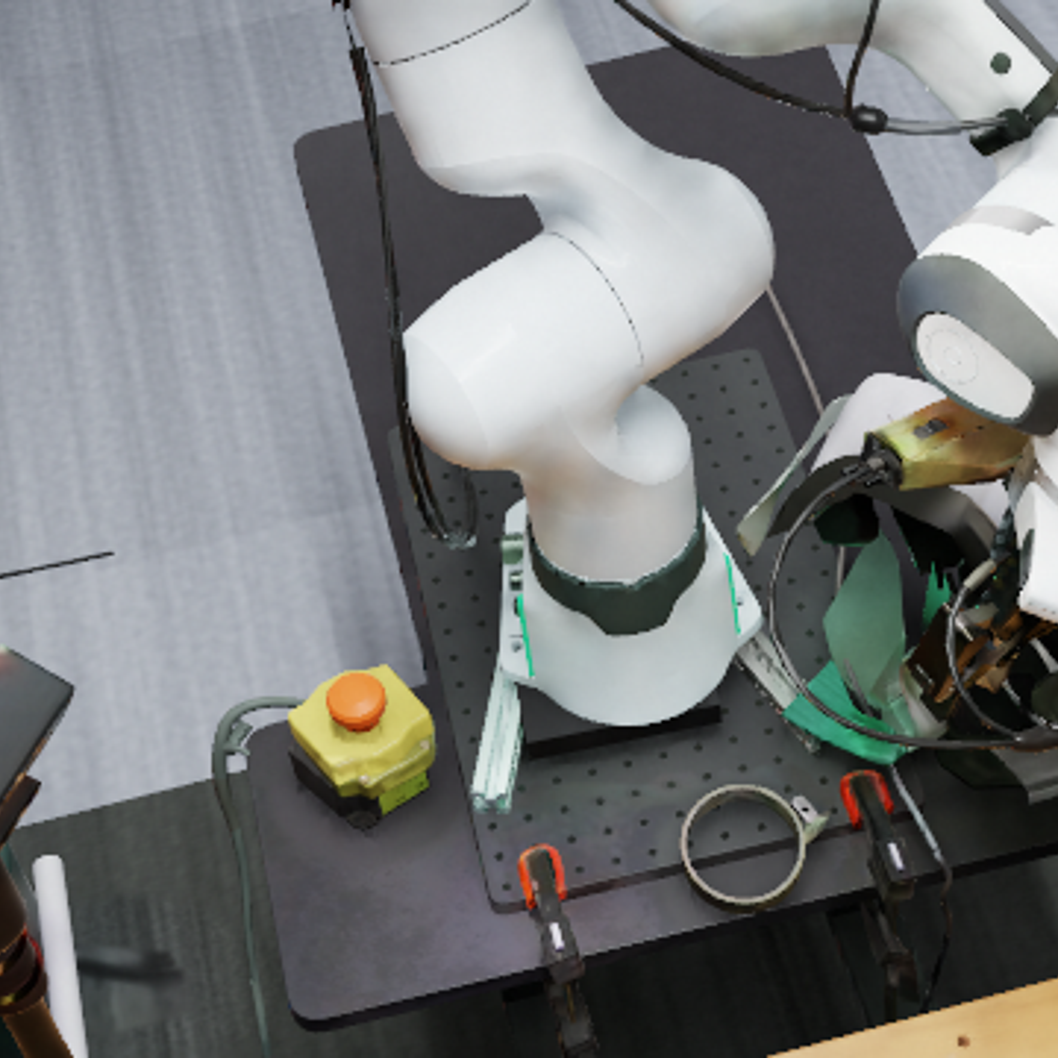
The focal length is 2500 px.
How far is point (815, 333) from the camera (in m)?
2.010
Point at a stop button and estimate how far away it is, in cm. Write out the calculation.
Pixel: (368, 733)
Endpoints: (321, 685), (403, 804)
Size in pixels = √((403 − 321)² + (804 − 685)²) = 145 px
Physical size ≈ 10.1 cm
Depth = focal length × physical size / size in pixels = 2500 × 10.1 / 145 = 174.1 cm
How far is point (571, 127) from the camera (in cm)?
141.9
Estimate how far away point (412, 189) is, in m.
2.174
